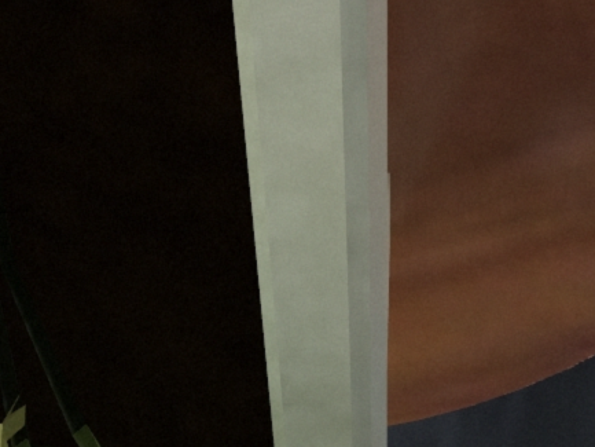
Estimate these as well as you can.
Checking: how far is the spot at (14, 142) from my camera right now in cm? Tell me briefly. 12 centimeters from the camera.
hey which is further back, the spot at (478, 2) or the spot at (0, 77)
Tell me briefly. The spot at (478, 2) is deeper.
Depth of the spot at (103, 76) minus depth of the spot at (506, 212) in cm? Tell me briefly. Depth difference is -12 centimeters.
